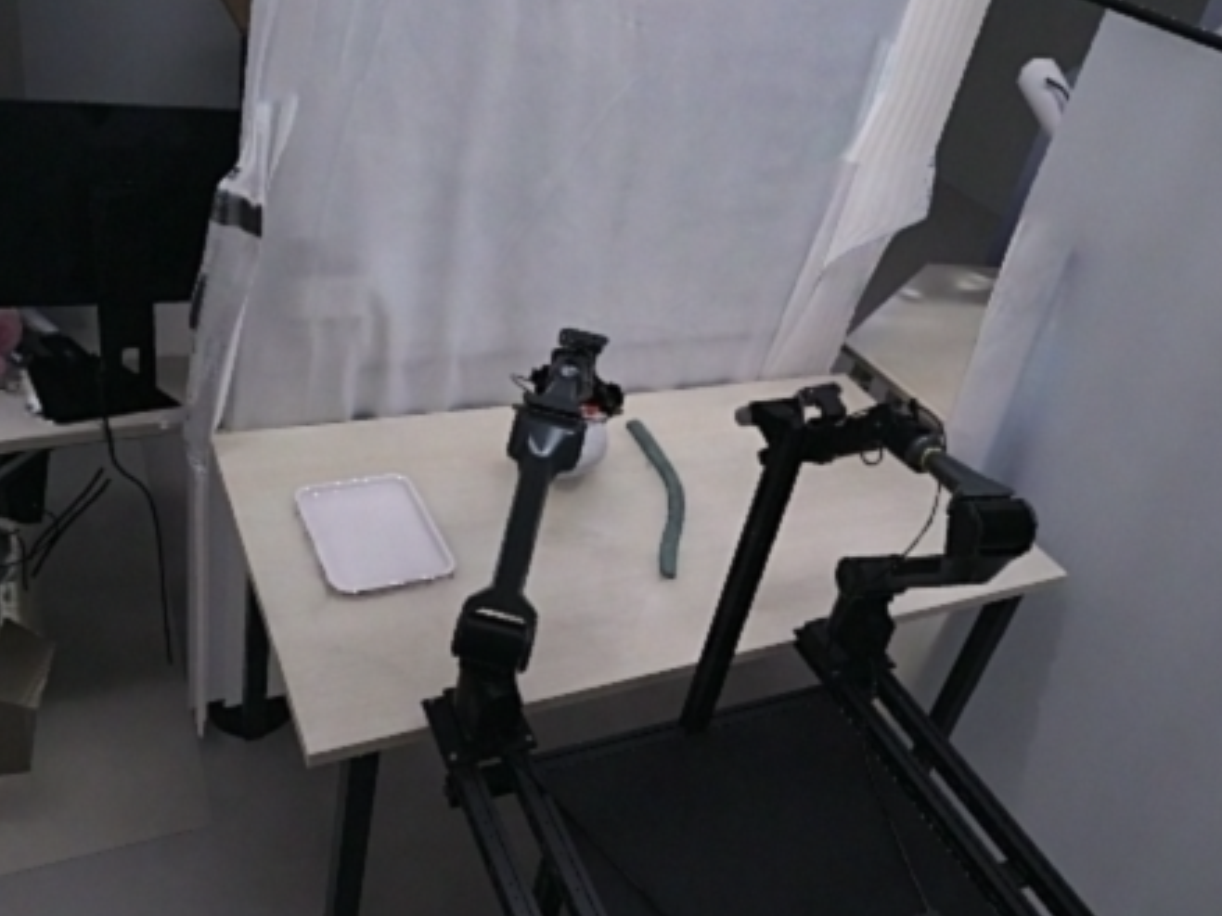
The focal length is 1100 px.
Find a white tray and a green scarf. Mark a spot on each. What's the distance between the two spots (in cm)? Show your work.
White tray: pixel (407, 549), depth ≈ 174.2 cm
Green scarf: pixel (675, 496), depth ≈ 197.5 cm
Offset in the image plane ≈ 44.3 cm
Depth offset = 197.5 − 174.2 = 23.3 cm
Straight-line distance = √(offset in the image plane² + depth offset²) = √(44.3² + 23.3²) = 50.1 cm
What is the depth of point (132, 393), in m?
1.913
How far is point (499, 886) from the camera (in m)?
1.266
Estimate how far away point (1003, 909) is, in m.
1.390
